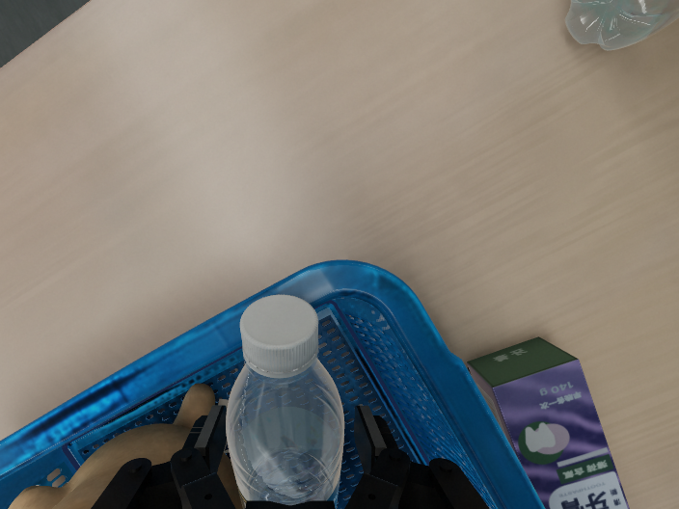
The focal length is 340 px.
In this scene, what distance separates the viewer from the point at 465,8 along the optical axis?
24.3cm

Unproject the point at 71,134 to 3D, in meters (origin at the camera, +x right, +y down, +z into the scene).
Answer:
(-0.204, -0.091, 0.233)

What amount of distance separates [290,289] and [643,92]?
27.0cm

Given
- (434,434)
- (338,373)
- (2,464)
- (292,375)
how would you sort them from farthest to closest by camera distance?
(338,373) → (434,434) → (2,464) → (292,375)

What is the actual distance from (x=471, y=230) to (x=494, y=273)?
0.036 metres

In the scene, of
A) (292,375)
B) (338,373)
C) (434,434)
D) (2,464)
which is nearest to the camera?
(292,375)

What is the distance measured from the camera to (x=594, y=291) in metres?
0.273

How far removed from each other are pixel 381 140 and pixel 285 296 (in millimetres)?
154

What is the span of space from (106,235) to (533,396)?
12.83 inches

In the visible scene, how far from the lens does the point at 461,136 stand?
25.3 cm

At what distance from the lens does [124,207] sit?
9.51 inches

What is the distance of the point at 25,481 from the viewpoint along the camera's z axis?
0.736 ft

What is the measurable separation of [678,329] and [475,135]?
0.203m

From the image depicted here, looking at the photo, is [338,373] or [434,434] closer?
[434,434]

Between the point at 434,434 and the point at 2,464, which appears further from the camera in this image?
the point at 434,434

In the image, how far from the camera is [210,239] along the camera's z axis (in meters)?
0.249

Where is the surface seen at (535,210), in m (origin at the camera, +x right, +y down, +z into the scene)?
(0.134, -0.030, 0.263)

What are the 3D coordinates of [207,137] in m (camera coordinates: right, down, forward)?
(-0.099, -0.086, 0.240)

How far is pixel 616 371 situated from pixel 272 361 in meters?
0.282

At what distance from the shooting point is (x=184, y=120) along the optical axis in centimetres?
23.8

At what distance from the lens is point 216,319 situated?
153 millimetres

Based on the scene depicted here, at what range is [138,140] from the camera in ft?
0.777

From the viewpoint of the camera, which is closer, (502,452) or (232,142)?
(502,452)
